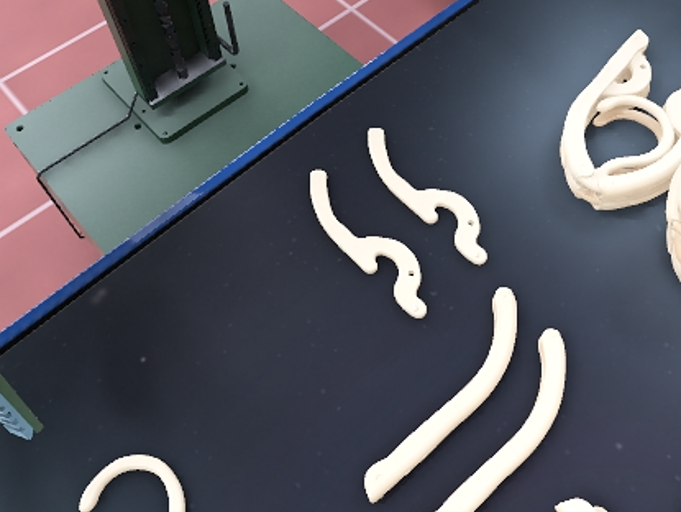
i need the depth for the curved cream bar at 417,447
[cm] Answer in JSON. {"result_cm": 31.9}
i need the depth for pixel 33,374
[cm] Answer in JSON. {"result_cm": 35.2}
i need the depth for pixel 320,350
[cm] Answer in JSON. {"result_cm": 35.4}
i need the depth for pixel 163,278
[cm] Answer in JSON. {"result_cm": 37.7}
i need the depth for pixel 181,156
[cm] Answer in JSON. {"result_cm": 101.9}
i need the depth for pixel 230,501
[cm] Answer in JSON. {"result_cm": 32.0}
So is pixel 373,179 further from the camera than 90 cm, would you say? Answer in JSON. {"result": false}
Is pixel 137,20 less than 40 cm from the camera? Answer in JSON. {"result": false}
